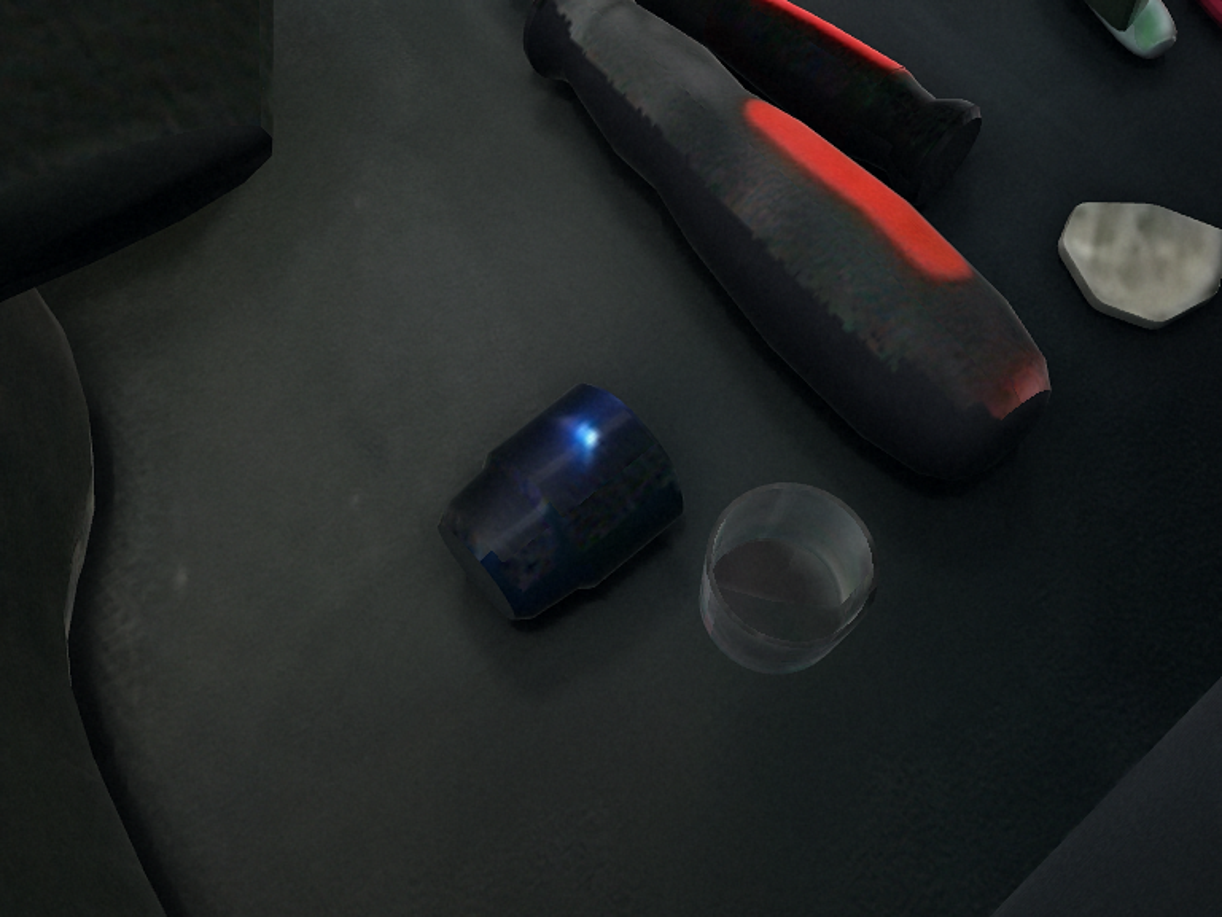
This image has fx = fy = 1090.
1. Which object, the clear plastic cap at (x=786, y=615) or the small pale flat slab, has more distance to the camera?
The small pale flat slab lies farther out.
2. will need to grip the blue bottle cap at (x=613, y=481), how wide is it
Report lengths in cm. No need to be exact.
That'd be about 3 cm.
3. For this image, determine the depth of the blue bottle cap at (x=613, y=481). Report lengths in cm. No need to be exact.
Estimated at 14 cm.
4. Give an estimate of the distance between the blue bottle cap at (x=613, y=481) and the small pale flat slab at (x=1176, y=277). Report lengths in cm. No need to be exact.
Estimated: 10 cm.
